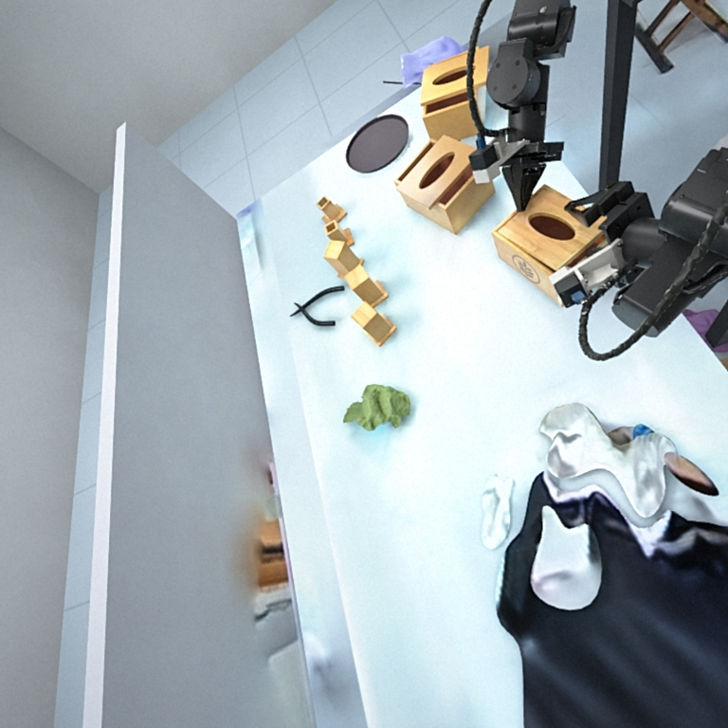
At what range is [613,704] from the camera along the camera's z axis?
500 millimetres

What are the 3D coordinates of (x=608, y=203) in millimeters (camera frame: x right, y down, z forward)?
(303, -199, 502)

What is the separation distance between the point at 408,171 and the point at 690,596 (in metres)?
0.847

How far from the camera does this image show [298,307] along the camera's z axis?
3.194 feet

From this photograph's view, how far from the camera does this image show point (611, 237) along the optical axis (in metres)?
0.499

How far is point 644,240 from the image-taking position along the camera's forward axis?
475 millimetres

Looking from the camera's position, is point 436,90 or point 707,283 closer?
point 707,283

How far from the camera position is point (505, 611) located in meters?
0.583

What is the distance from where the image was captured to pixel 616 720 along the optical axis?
1.621 ft

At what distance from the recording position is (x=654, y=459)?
557 mm

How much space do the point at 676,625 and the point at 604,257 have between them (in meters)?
0.463

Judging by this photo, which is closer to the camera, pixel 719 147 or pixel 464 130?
pixel 719 147

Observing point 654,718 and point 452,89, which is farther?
point 452,89

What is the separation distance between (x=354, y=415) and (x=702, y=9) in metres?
1.917

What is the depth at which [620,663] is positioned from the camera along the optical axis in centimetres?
51.1

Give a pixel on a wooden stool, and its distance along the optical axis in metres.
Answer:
(718, 23), 1.460 metres

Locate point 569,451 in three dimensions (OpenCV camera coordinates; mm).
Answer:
(306, 131, 604)

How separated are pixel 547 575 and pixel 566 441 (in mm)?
190
